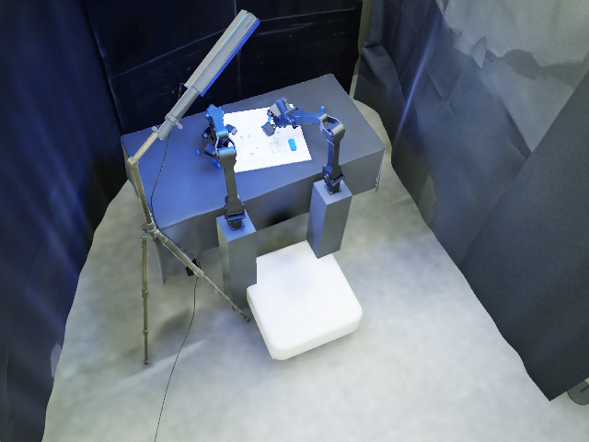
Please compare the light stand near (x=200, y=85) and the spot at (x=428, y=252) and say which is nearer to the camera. The light stand near (x=200, y=85).
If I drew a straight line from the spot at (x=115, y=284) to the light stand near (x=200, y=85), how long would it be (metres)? 1.55 metres.
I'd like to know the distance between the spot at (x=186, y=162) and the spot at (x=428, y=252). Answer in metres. 1.56 metres.
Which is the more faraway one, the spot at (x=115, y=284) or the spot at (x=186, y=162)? The spot at (x=115, y=284).
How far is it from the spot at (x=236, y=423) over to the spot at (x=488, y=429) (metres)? 1.27 metres.
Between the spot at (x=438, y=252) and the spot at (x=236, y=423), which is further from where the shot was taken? The spot at (x=438, y=252).
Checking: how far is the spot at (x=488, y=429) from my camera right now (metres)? 2.88 metres.
